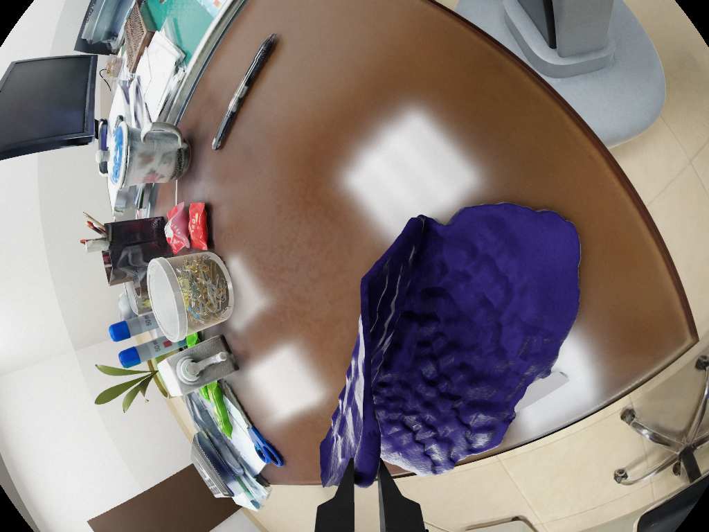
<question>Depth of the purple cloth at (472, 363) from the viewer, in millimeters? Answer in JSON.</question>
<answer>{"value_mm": 177}</answer>
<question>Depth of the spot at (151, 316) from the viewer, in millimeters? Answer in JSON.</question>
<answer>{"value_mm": 363}</answer>
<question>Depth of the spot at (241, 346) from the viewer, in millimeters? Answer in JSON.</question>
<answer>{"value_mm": 330}</answer>
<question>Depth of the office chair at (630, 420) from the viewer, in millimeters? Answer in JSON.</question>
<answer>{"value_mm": 561}</answer>
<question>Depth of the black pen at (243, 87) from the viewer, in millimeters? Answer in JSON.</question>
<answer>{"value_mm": 242}</answer>
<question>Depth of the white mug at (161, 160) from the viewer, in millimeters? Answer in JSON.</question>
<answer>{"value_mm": 283}</answer>
